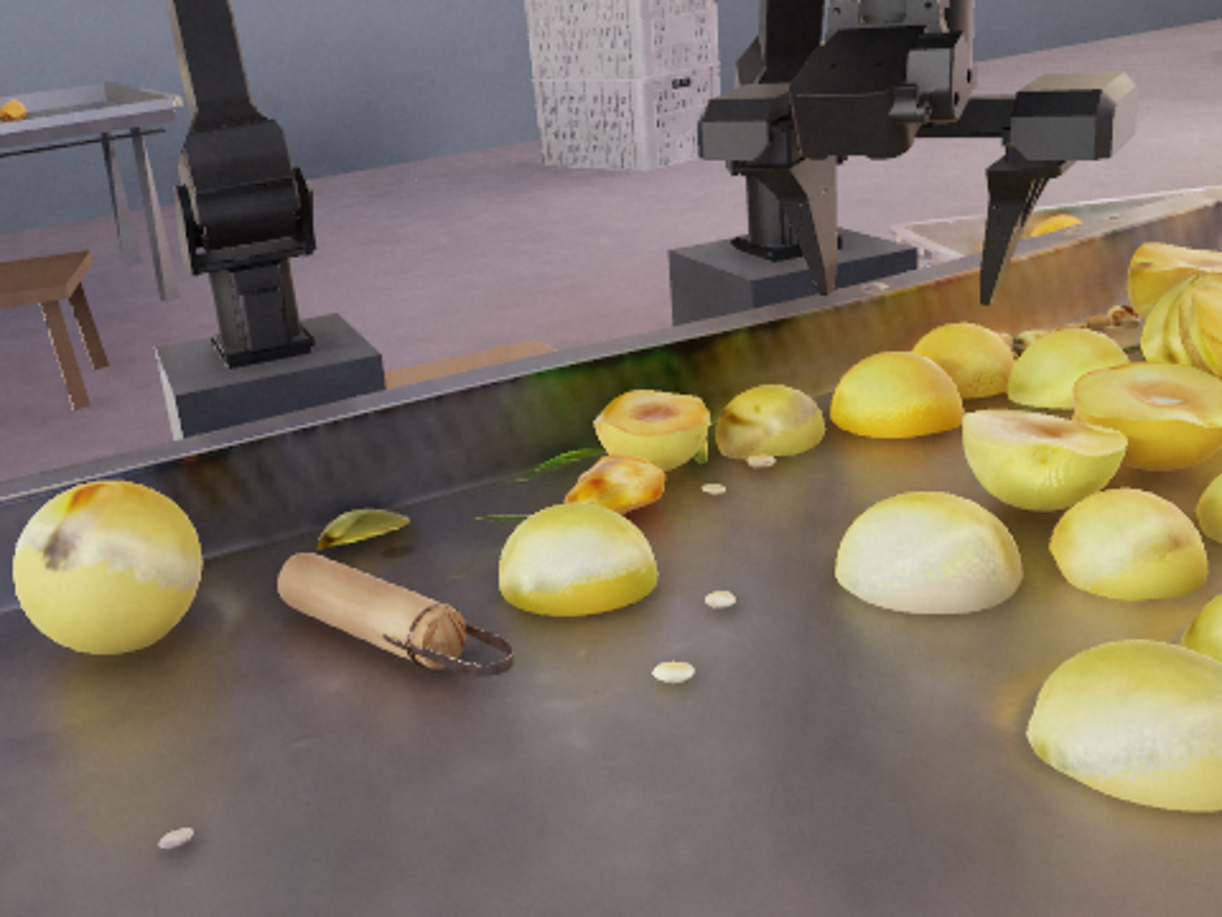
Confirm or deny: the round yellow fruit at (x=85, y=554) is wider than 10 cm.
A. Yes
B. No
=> B
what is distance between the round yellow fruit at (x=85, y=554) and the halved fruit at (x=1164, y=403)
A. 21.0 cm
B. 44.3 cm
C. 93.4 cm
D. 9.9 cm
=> B
